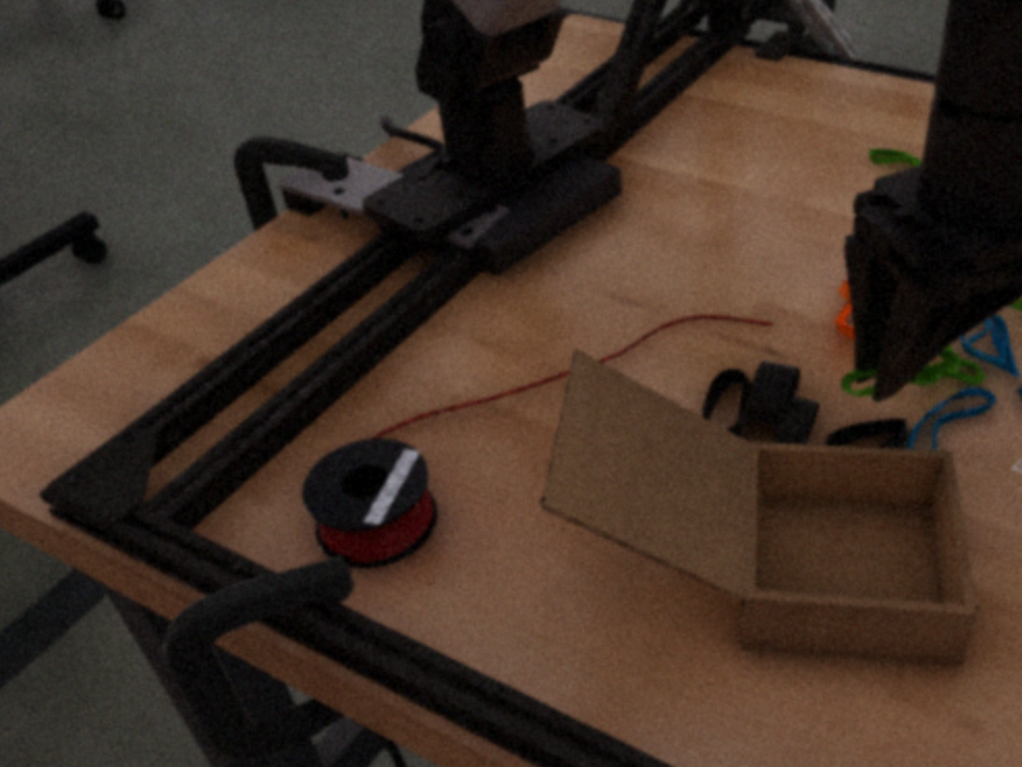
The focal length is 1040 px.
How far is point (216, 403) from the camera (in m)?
0.644
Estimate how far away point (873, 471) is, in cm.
55.4
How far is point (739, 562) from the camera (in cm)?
49.2
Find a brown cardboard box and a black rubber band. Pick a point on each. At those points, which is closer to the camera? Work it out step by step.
Brown cardboard box: at (782, 529), depth ≈ 55.9 cm
Black rubber band: at (778, 378), depth ≈ 61.6 cm
Depths: 55.9 < 61.6
Closer: brown cardboard box
